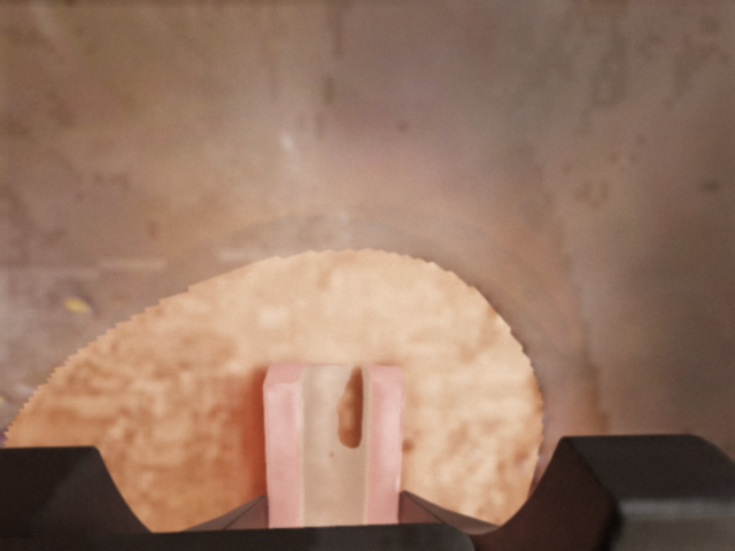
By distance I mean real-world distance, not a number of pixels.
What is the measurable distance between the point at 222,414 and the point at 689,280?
0.506ft

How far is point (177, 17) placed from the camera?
8.3cm

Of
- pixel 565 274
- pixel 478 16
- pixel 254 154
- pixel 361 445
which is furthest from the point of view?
pixel 361 445

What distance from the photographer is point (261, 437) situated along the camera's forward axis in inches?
5.85

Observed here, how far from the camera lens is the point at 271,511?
14.2cm

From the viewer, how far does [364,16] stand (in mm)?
86

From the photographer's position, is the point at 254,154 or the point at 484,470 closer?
the point at 254,154

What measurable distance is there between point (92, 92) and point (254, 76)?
0.04 m

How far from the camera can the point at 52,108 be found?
9.1 centimetres

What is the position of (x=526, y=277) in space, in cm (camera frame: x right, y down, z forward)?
(5.1, 0.1, 13.3)

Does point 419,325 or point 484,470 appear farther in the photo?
point 484,470

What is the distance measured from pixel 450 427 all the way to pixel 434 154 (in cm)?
9.8

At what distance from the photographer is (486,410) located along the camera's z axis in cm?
15.2

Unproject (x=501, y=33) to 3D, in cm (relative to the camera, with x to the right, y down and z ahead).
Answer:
(2.9, -5.2, 8.8)

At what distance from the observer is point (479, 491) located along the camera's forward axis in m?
0.16

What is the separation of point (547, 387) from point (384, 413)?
6.5 cm

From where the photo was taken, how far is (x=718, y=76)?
0.288 feet

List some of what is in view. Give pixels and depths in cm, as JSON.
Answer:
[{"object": "pink grey block", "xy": [309, 474], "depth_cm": 15.3}]
